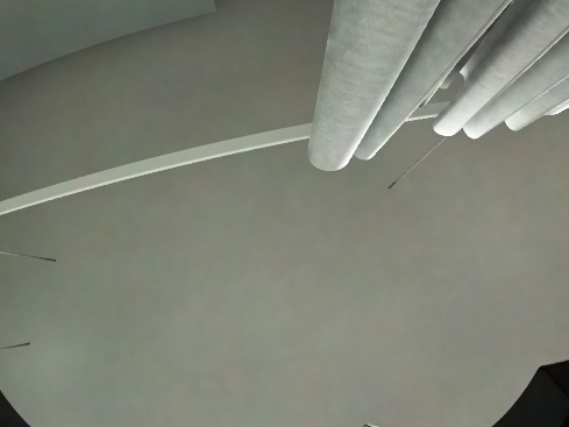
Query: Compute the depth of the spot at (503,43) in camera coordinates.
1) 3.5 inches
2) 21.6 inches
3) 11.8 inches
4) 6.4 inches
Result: 2)
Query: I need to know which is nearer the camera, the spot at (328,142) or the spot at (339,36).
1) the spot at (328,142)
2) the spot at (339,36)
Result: 2)
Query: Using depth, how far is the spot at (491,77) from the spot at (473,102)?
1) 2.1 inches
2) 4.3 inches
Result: 2)
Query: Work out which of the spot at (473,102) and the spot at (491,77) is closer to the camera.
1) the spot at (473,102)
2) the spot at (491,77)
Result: 2)
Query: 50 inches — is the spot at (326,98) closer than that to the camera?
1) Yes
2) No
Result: 1)
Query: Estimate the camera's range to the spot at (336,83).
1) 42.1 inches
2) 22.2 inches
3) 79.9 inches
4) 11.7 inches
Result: 2)
